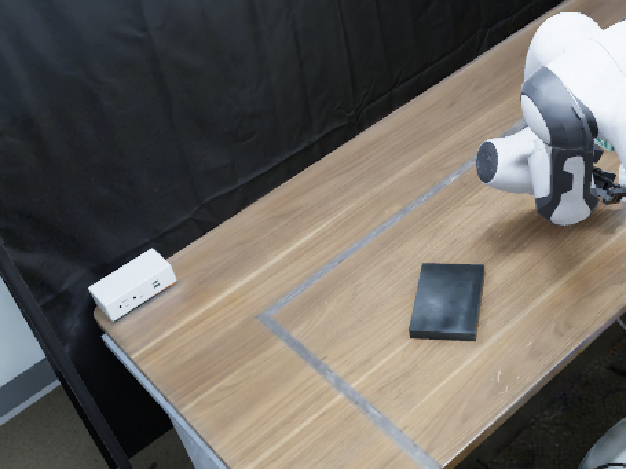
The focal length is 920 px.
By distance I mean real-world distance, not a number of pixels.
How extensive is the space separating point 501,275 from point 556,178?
0.355 meters

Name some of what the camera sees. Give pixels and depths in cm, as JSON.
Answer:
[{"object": "black box lid", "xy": [460, 297], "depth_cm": 159.7}, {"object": "small white box", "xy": [123, 290], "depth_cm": 174.0}]

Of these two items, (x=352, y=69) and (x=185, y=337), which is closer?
(x=185, y=337)

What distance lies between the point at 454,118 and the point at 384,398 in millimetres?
748

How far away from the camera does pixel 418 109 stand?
6.747 ft

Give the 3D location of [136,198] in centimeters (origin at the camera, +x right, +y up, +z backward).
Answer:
(-32.3, 6.7, -174.1)

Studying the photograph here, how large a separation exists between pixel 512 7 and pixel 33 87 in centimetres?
117.6

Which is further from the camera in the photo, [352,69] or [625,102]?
[352,69]

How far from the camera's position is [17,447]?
271.1cm

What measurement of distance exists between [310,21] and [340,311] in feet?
1.896

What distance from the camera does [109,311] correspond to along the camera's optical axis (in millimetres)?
1733

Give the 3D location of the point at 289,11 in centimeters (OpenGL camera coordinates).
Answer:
(-4.4, 42.6, -176.4)

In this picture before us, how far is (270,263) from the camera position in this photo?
5.865 ft

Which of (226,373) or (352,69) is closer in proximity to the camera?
(226,373)

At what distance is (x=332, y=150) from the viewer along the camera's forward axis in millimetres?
2007

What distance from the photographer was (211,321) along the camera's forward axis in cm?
170.8

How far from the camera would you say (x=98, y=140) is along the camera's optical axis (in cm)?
163.2

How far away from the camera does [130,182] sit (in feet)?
5.622
